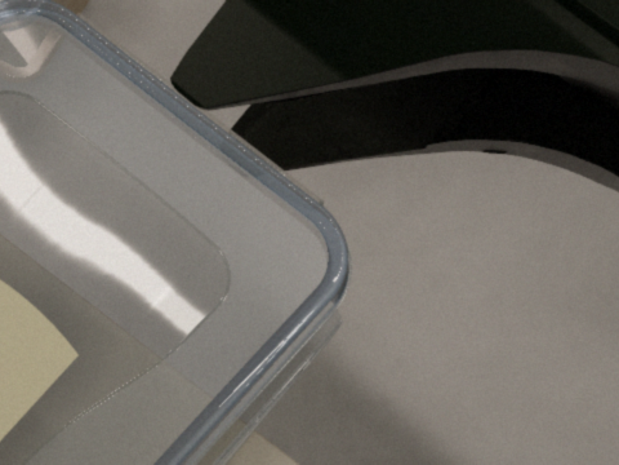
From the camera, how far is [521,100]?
402 millimetres

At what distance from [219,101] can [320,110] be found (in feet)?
0.238

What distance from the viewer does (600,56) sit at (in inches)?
12.21

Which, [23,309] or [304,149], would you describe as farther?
[304,149]

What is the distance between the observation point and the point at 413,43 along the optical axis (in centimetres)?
32.4

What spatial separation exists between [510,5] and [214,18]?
0.237ft

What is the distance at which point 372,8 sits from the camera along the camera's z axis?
327mm

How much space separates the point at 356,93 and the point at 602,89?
7.0cm

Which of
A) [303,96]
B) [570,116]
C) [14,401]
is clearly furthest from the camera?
[570,116]

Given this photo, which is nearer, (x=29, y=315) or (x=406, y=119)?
(x=29, y=315)

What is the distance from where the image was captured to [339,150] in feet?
1.318

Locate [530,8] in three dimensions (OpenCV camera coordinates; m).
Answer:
(0.050, -0.050, 0.314)

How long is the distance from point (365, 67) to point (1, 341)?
10.7 centimetres

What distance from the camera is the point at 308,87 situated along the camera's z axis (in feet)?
1.092

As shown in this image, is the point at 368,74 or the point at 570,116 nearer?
the point at 368,74

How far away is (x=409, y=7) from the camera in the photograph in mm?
324

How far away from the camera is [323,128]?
0.404 metres

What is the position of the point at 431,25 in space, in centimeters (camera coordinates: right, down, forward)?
(2.8, -4.8, 32.2)

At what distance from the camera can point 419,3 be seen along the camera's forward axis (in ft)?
1.058

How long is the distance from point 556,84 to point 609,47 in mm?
93

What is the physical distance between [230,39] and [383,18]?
3.9 centimetres

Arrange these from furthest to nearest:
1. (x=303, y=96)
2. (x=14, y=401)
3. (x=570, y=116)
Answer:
1. (x=570, y=116)
2. (x=303, y=96)
3. (x=14, y=401)

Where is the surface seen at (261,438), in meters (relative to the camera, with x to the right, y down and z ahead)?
(-0.012, 0.052, 0.349)
